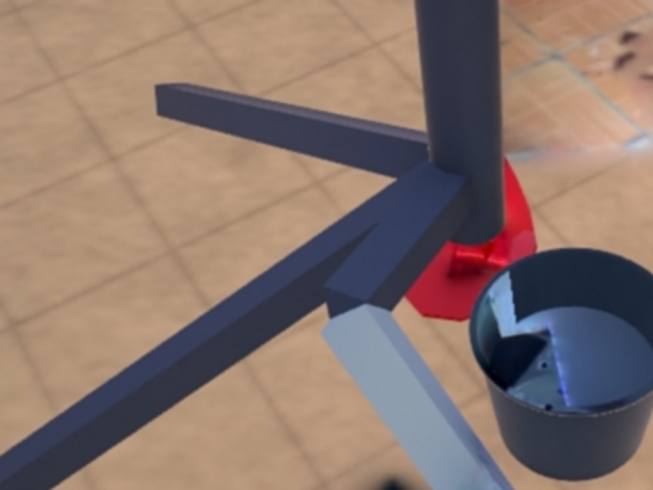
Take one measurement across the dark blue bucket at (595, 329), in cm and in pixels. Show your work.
Actual span ~ 33.7 cm
Edges: (519, 462), (609, 253)
Span in pixels = sqrt((609 - 519)**2 + (462 - 253)**2) = 228 px
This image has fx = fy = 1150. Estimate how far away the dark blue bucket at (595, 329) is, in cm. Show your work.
Depth = focal length * actual span / span in pixels = 1150 * 33.7 / 228 = 170.0 cm
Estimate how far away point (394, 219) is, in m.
1.437
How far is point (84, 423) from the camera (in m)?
1.632
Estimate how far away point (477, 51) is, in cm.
134.7
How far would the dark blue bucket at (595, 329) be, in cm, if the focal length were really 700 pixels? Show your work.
Depth = focal length * actual span / span in pixels = 700 * 33.7 / 228 = 103.5 cm
